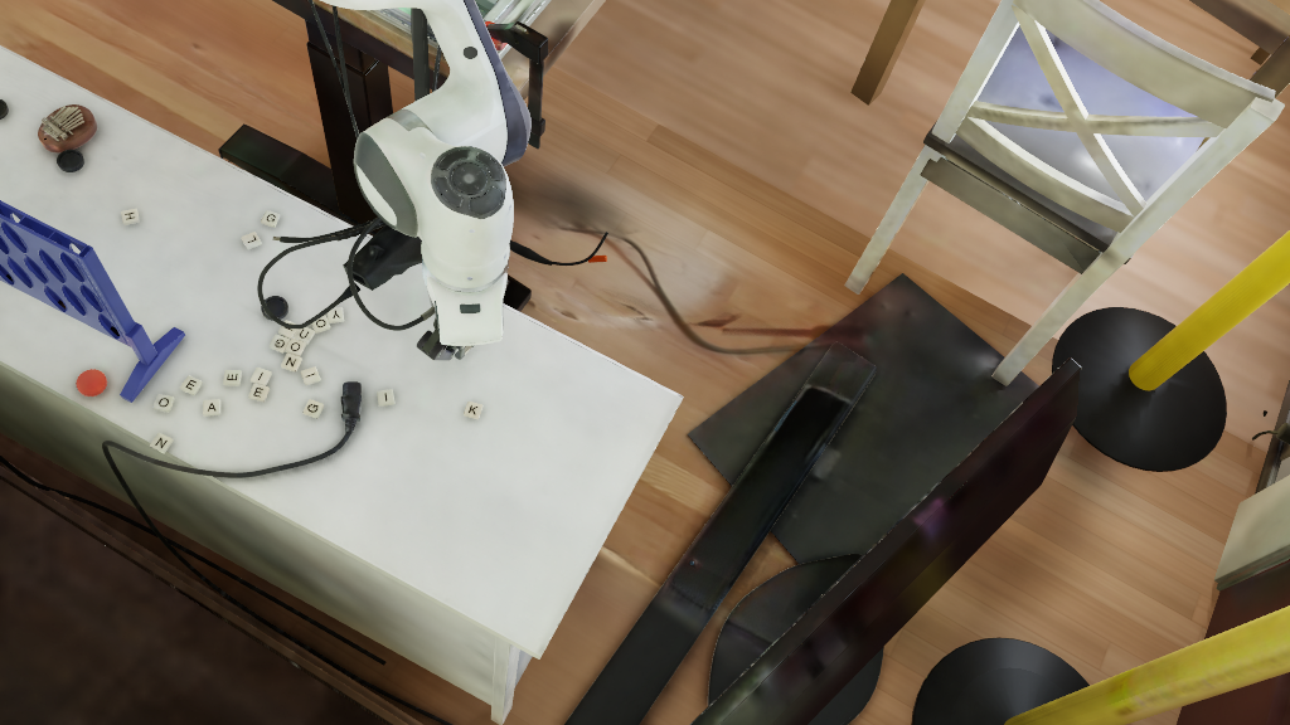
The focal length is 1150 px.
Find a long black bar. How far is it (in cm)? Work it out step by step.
Pixel: (713, 545)
Opposite edges: (700, 531), (746, 563)
Size in the image = sqrt((746 - 700)^2 + (563 - 531)^2) = 56 px
Physical size ≈ 9.5 cm
Distance from the camera = focal length * physical size / size in the image = 1150 * 9.5 / 56 = 195.1 cm
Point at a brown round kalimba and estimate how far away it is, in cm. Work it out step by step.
Pixel: (78, 130)
Opposite edges: (40, 142), (92, 115)
Size in the image = sqrt((92 - 40)^2 + (142 - 115)^2) = 59 px
Physical size ≈ 7.0 cm
Distance from the camera = focal length * physical size / size in the image = 1150 * 7.0 / 59 = 136.4 cm
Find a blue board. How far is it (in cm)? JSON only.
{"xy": [30, 261], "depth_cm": 122.6}
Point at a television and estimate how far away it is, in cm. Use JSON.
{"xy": [814, 655], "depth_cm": 135.9}
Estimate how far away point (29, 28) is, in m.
2.268
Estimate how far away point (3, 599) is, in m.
1.795
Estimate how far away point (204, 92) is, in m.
2.253
